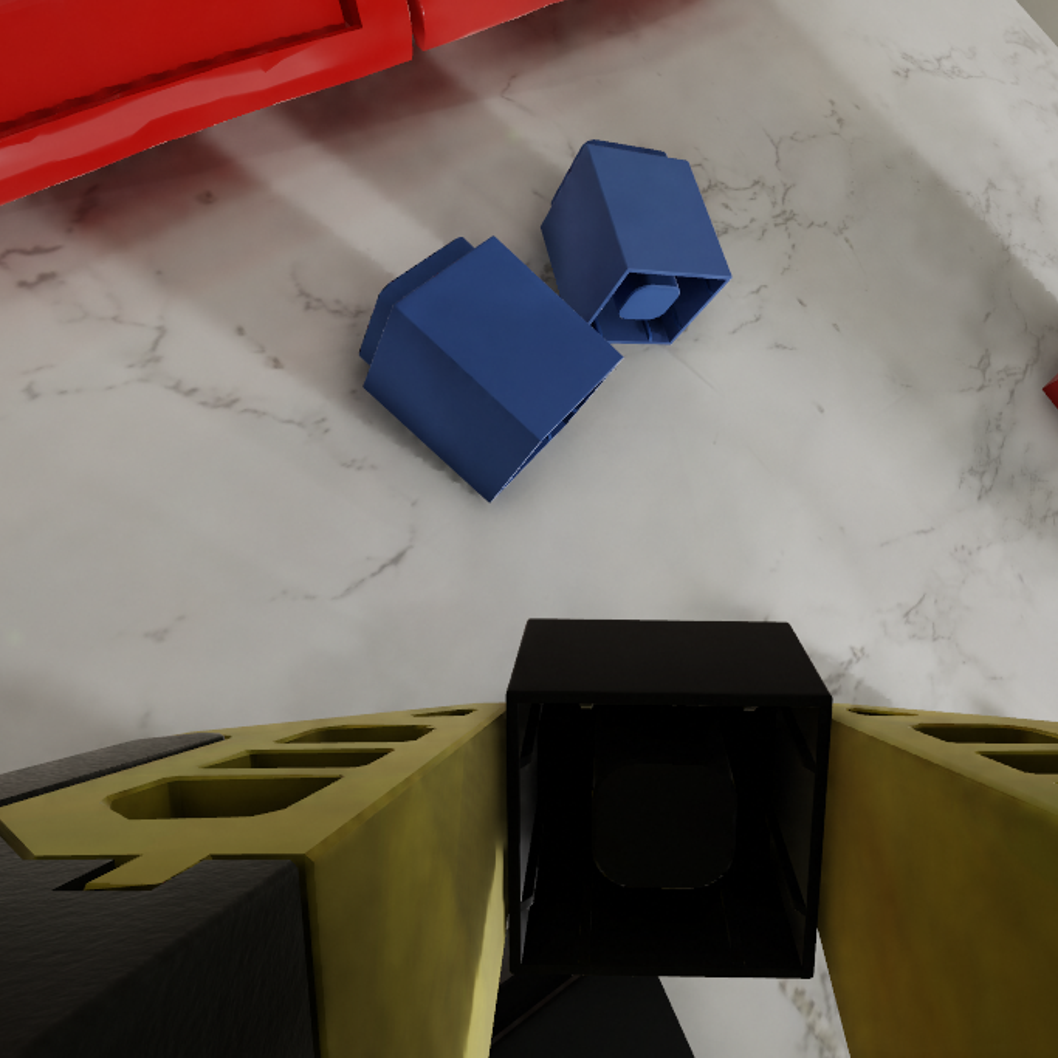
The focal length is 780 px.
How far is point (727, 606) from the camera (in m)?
0.191
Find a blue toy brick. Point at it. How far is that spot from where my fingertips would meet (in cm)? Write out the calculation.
Where the fingertips would meet: at (653, 743), depth: about 9.6 cm
Blue toy brick: at (612, 257), depth: about 18.6 cm
Ahead = object depth - fingertip depth = 18.6 - 9.6 = 9.0 cm
Right of the fingertips: about -0.5 cm
Down from the fingertips: about -8.4 cm
Straight-line distance = sqrt(ahead^2 + right^2 + down^2) = sqrt(9.0^2 + (-0.5)^2 + (-8.4)^2) = 12.3 cm
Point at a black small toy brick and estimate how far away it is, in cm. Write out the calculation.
Position in the image: (682, 812)
Edge pixels: (506, 796), (825, 800)
Apparent size = sqrt((825 - 506)^2 + (800 - 796)^2) = 319 px
Physical size: about 3.1 cm
Depth = focal length * physical size / apparent size = 780 * 3.1 / 319 = 7.6 cm
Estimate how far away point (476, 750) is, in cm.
6.5
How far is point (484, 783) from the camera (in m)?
0.069
